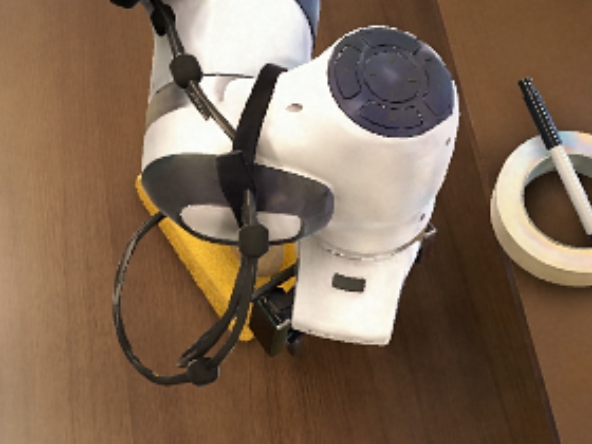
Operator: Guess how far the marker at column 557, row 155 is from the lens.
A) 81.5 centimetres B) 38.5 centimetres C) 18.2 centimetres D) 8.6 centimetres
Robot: A
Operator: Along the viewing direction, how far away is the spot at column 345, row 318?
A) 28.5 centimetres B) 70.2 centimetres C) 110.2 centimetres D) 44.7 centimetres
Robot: B
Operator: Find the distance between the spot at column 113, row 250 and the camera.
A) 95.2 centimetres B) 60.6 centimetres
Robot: A
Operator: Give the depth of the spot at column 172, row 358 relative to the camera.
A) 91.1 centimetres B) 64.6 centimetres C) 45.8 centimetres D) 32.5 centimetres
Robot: A
